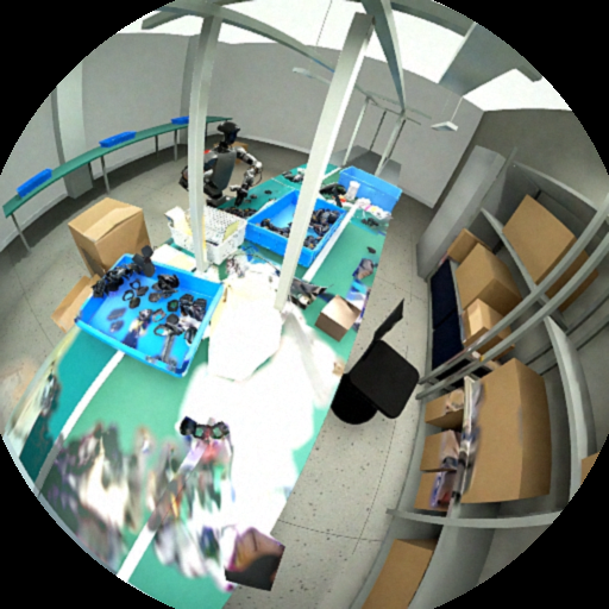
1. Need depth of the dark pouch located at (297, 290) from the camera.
36.3 inches
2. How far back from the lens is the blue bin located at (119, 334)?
26.6 inches
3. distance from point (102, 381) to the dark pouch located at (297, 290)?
33.7 inches
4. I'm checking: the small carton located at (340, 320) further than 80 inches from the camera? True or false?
false
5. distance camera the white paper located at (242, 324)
33.1 inches
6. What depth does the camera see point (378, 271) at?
98.7 inches
